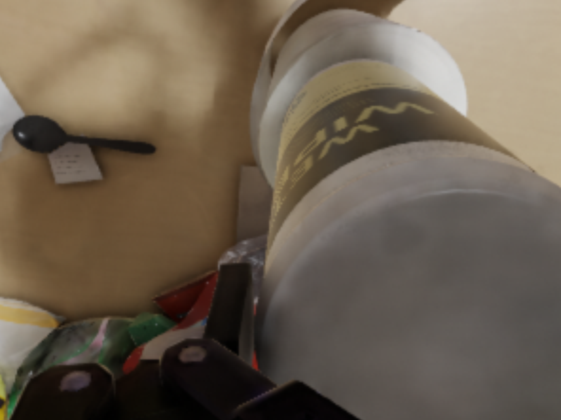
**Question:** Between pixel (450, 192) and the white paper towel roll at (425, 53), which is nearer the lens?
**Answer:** pixel (450, 192)

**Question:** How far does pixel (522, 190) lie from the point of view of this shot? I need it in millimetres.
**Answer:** 120 millimetres

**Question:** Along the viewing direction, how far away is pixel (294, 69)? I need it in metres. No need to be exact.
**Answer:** 0.32 metres

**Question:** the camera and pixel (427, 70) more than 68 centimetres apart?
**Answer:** nope

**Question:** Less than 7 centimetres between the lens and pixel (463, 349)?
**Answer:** nope

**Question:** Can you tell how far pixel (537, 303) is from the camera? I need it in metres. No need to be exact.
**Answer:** 0.13 metres

